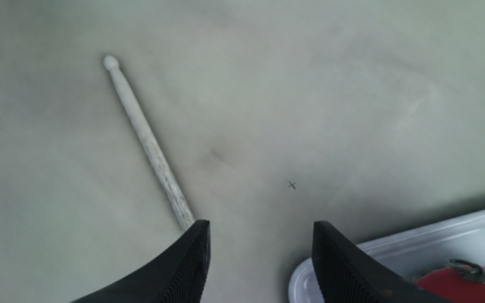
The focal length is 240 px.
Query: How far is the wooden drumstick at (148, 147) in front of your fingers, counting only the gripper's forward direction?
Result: About 12.4 centimeters along the axis.
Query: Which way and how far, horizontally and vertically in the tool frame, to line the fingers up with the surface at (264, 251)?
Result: To line the gripper up with the surface at (264, 251) in its own frame, it should move 0.8 centimeters right and 8.6 centimeters down.
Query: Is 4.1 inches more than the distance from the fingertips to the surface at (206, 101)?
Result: no
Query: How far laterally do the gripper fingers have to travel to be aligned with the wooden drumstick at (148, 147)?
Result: Roughly 11.0 centimeters left for the wooden drumstick at (148, 147).
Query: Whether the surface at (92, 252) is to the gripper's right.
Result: no
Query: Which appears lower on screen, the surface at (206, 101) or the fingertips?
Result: The fingertips are lower in the picture.
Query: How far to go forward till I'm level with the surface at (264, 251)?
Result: 9.8 centimeters forward.
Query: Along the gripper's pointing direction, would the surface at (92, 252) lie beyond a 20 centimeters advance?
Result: no
